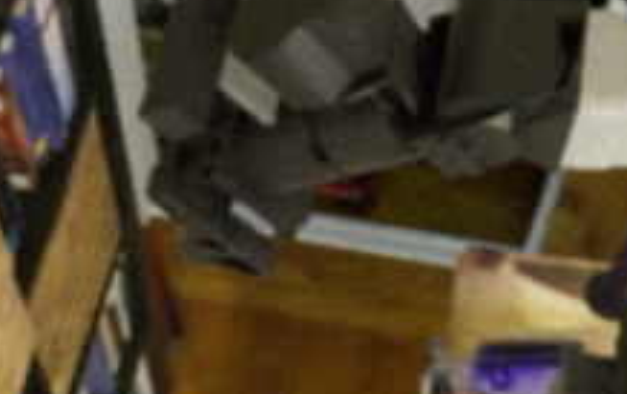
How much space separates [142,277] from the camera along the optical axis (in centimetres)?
210.2

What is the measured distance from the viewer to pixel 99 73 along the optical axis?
1.62 metres

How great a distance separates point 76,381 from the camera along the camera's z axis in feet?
5.88

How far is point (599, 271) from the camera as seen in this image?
1.64m

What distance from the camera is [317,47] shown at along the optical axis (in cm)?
62.4

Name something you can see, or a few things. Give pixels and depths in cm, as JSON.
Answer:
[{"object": "blue book", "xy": [27, 15], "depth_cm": 134.9}]

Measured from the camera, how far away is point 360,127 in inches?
26.34

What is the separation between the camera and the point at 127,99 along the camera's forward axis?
94.89 inches

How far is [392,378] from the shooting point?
2.60m
